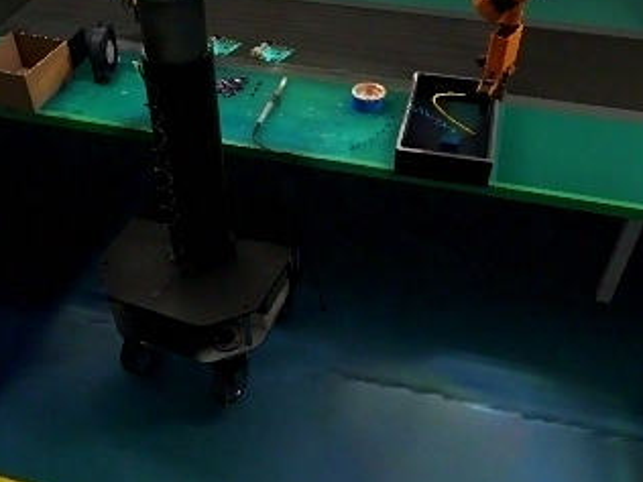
Work out how far the brown open box seen at (23, 96) is from the black fan seen at (104, 59).
[A] 0.13 m
[B] 0.50 m
[C] 0.26 m
[D] 0.07 m
=> C
depth check: the brown open box seen at (23, 96) vs the surface at (568, 37), which is farther
[A] the brown open box seen at (23, 96)
[B] the surface at (568, 37)
=> B
Is the black fan seen at (104, 59) less than 5 m away from where the picture was taken?
[A] Yes
[B] No
=> A
Which sits in front relative to the camera, the black tray seen at (450, 100) or the surface at (601, 304)?
[A] the surface at (601, 304)
[B] the black tray seen at (450, 100)
=> B
What's the straight distance from the surface at (393, 352) over to the surface at (64, 59)?
[A] 0.72 m
[B] 1.27 m
=> B
How far into the scene is the surface at (11, 324), counting from the camera?
[A] 4.89 m
[B] 2.24 m
=> B
Could you tell me how far apart the black tray seen at (450, 100) and the surface at (580, 33) really are?
[A] 0.62 m
[B] 1.12 m
=> A
